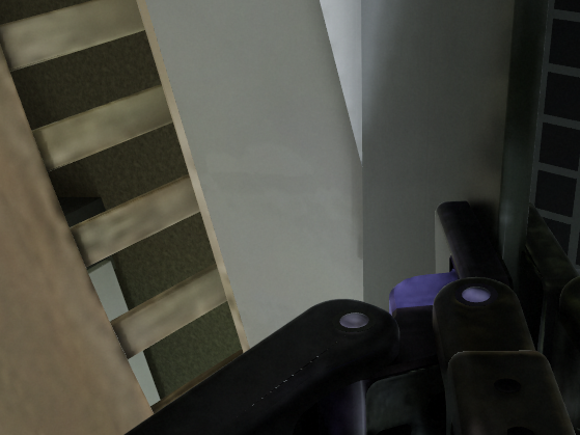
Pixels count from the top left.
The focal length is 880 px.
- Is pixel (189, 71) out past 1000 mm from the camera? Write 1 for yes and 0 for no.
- 0
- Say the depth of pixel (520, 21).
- roughly 126 mm
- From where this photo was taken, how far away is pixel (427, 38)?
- roughly 199 mm
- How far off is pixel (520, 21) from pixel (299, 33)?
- roughly 272 mm
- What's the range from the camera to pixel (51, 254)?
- roughly 508 mm
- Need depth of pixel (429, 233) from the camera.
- roughly 213 mm
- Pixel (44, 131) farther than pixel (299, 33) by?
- roughly 120 mm
